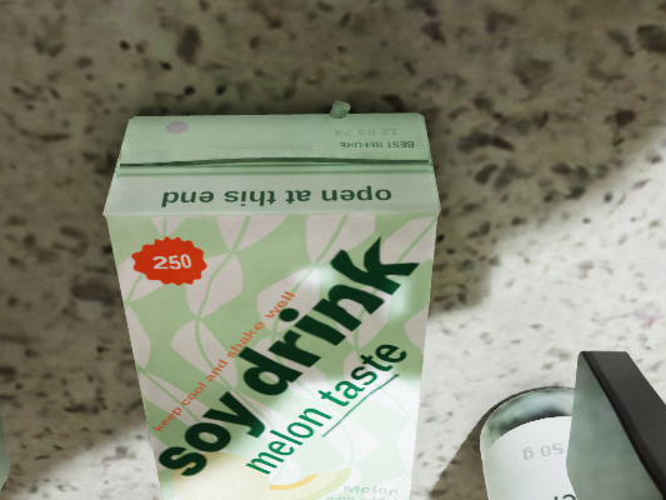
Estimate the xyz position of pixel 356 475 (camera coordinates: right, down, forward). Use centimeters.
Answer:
(0.6, 5.8, 23.4)

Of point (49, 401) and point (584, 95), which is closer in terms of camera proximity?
point (584, 95)

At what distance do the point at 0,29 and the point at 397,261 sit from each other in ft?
0.32

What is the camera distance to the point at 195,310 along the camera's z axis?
0.639 ft

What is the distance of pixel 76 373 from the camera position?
262 millimetres

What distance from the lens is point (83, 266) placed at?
0.774 ft

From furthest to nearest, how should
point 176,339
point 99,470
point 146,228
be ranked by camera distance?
1. point 99,470
2. point 176,339
3. point 146,228

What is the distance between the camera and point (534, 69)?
0.20 m

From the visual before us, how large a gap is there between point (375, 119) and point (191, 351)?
66mm

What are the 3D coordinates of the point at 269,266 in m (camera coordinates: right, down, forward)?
(-0.013, 0.003, 0.187)

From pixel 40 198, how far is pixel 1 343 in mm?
55

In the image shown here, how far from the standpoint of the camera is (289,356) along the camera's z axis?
204 millimetres

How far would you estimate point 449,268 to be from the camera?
9.41 inches

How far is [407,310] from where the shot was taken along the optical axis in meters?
0.20

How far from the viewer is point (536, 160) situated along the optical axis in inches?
8.57

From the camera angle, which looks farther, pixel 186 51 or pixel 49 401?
pixel 49 401

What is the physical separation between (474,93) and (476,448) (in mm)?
129
